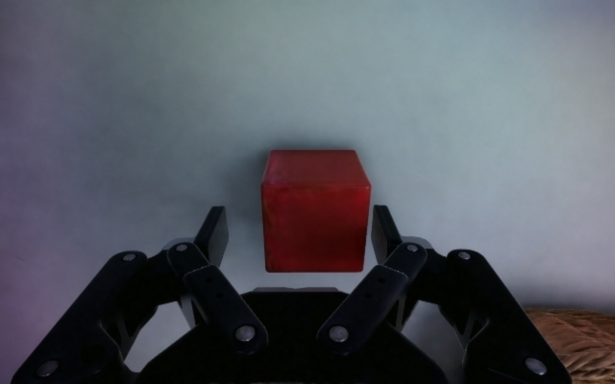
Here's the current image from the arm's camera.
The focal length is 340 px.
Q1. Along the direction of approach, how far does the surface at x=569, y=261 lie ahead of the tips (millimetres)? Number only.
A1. 23

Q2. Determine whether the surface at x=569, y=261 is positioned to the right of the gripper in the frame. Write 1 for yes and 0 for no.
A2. 1

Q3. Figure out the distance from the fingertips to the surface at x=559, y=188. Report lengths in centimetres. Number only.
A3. 16.1

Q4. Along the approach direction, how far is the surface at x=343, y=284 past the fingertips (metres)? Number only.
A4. 0.021

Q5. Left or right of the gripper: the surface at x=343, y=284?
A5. right

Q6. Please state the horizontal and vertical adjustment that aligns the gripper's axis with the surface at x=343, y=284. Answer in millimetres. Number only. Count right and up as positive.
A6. (30, -69)

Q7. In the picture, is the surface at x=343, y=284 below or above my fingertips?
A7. below

